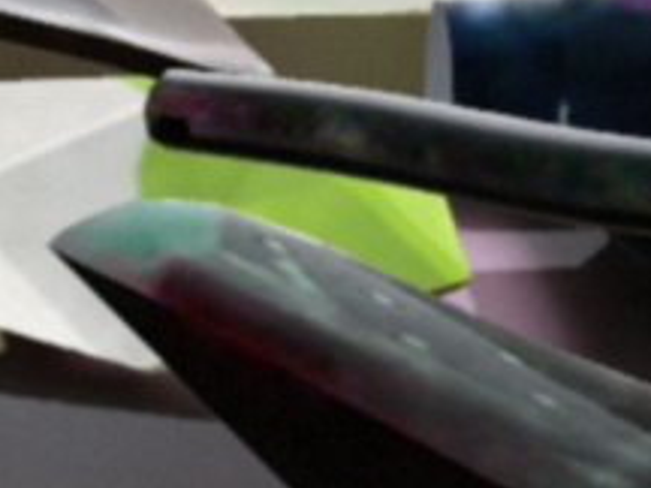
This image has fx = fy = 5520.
Input: How far is the surface at <480, 429> from me, looking through this camera?
A. 0.41 metres
B. 1.22 metres
C. 0.70 metres
D. 2.11 metres
Output: C
Input: What's the depth of the surface at <113, 188> in this frame?
A. 0.81 metres
B. 0.49 metres
Output: A
Input: Tell me the distance between the camera and the surface at <173, 393>.
A. 0.27 metres
B. 0.15 metres
C. 0.46 metres
D. 0.80 metres
Output: D
Input: What's farther from the viewpoint: the surface at <501, 450> or the surface at <22, 37>?
A. the surface at <501, 450>
B. the surface at <22, 37>
Output: B
Input: How far is it from the surface at <22, 37> over to the surface at <381, 224>?
A. 0.03 metres
B. 0.06 metres
C. 0.01 metres
D. 0.12 metres
Output: B
Input: depth of the surface at <191, 444>
A. 2.06 metres
B. 0.79 metres
C. 1.27 metres
Output: B
Input: Say the depth of the surface at <381, 224>.
A. 0.42 metres
B. 0.21 metres
C. 0.81 metres
Output: C
